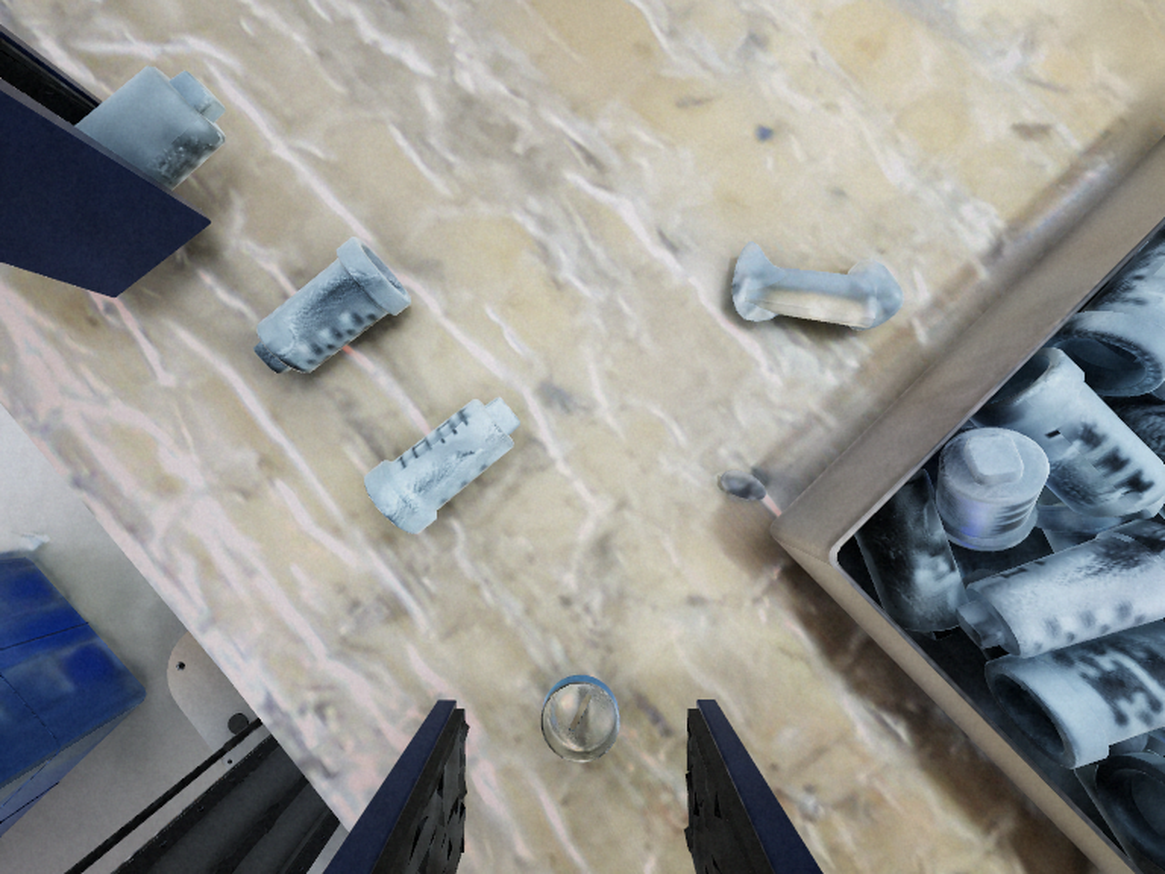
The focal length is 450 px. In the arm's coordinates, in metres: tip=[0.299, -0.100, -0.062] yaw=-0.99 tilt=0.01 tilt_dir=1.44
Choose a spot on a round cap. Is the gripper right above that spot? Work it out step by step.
Round cap: pixel (593, 724)
Going straight down, the gripper lands at: (578, 709)
Gap right in the picture ≈ 0.003 m
Gap up in the picture ≈ -0.002 m
Picture right, in the arm's axes = (cos(yaw), sin(yaw)) = (cos(-0.99), sin(-0.99)) = (0.549, -0.836)
Picture up, in the arm's axes = (-sin(yaw), cos(yaw)) = (0.836, 0.549)
Move = gap right × picture right + gap up × picture up = 0.003 × (0.549, -0.836) + (-0.002) × (0.836, 0.549) = (0.000, -0.004) m
Goal = tip + move = (0.299, -0.100) + (0.000, -0.004) = (0.299, -0.104) m
Distance to move = √(0.000² + (-0.004)²) = 0.004 m
Lined up (within 0.02 m)? 0.004 < 0.02, so yes
